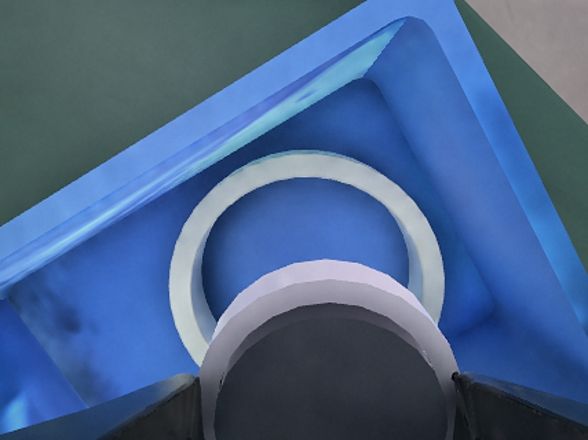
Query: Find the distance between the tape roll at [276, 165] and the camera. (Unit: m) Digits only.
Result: 0.146
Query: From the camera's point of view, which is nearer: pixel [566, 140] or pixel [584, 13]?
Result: pixel [566, 140]
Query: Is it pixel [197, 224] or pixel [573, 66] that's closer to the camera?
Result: pixel [197, 224]
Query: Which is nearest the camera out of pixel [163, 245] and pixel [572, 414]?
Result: pixel [572, 414]
